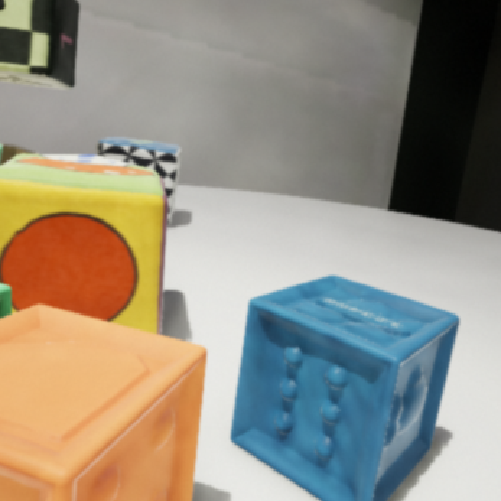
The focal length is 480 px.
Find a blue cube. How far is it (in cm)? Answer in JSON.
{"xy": [361, 399], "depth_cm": 14.1}
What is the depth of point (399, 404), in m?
0.145
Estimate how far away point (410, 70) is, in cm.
110.0
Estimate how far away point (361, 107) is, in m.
1.085
